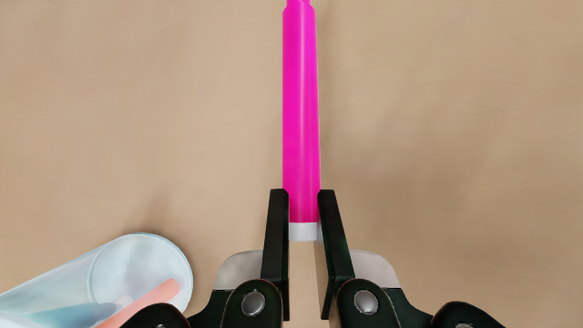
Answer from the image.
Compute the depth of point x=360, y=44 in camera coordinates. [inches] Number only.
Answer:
7.1
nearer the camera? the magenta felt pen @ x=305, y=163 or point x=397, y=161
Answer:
magenta felt pen @ x=305, y=163
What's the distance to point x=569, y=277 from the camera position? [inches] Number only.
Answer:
7.5
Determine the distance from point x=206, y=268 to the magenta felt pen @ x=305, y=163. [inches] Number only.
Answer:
6.0
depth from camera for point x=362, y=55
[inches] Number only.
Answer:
7.1
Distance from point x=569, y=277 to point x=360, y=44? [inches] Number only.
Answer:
10.1
